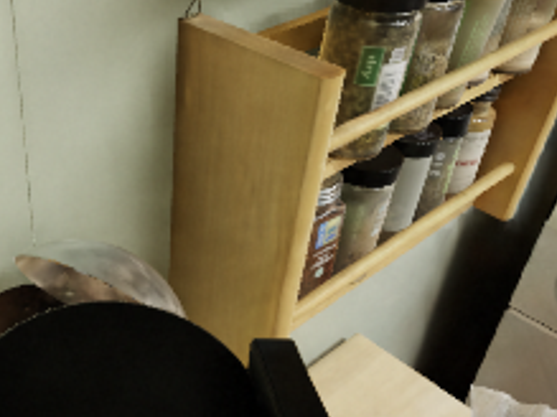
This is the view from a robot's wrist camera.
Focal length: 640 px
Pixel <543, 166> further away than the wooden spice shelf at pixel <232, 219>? Yes.
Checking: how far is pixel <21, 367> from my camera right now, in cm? 10.0 centimetres.
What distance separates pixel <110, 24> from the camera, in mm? 306 millimetres.
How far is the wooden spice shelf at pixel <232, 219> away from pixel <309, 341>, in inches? 13.9 inches.
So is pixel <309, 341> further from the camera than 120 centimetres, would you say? No.
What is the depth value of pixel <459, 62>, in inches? 17.9 inches.
